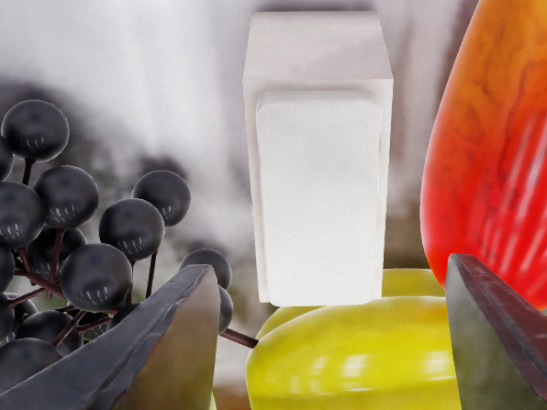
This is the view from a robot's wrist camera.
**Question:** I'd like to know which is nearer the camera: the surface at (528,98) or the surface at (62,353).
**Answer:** The surface at (528,98).

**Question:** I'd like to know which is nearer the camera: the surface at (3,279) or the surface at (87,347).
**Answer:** The surface at (87,347).

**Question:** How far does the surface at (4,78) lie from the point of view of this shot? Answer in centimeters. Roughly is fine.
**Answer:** 20 cm.

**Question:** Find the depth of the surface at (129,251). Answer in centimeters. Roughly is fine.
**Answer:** 19 cm.

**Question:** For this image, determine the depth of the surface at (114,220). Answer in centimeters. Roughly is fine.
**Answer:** 19 cm.

